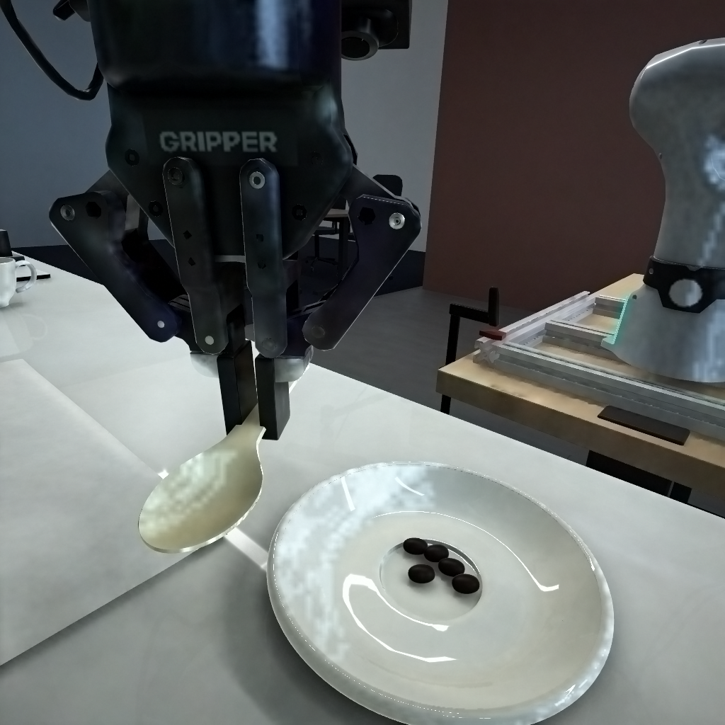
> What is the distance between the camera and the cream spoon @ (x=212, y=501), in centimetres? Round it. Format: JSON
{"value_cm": 16}
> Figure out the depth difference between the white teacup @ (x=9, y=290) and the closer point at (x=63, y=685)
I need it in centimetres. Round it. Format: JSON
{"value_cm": 37}
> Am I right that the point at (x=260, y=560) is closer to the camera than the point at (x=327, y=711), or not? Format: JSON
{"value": false}
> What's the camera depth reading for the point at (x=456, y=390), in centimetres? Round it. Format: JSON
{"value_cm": 74}
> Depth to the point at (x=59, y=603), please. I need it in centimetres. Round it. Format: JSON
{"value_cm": 16}
